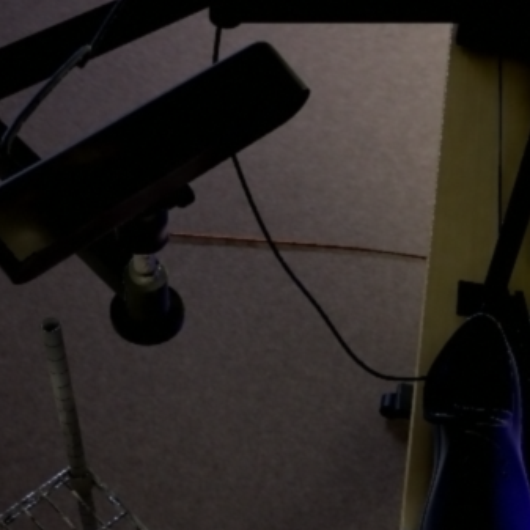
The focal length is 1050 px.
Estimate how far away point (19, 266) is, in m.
0.428
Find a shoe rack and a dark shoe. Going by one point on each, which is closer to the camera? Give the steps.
Shoe rack: at (84, 475), depth ≈ 134.8 cm
Dark shoe: at (482, 442), depth ≈ 91.9 cm
Comparison: 91.9 < 134.8
Closer to the camera: dark shoe
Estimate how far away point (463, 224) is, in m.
1.202
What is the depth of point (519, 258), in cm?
118.1
